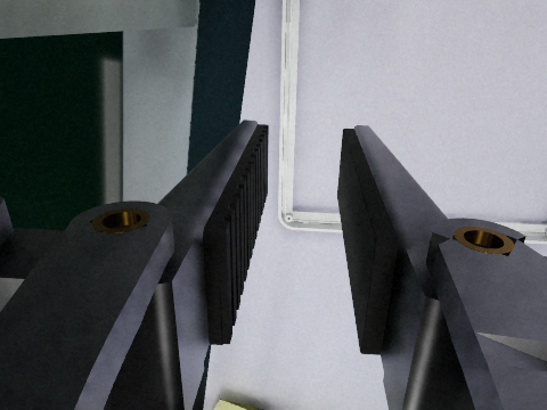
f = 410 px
Q1. Guess how far the spot at pixel (67, 193) is from the lens. Measure in millimeters.
A1. ~281 mm

Q2. Relative to the camera, is the spot at pixel (32, 294) nearer than the spot at pixel (97, 73)? (Y/N)
A2. Y

Q3. Work out how far the spot at pixel (101, 289) is from the spot at pixel (67, 193). Measure in millimeters.
A3. ~276 mm

Q4. I need the actual distance from the spot at pixel (241, 248) to the spot at pixel (41, 185), not the on-screen one. Measure in millimeters.
A4. ~256 mm

Q5. Can you tell how far the spot at pixel (41, 185) is from the camera, in millimeters?
A5. ~281 mm

Q6. Can you tell me whether the spot at pixel (49, 60) or the spot at pixel (241, 248) is closer to the camera?
A6. the spot at pixel (241, 248)

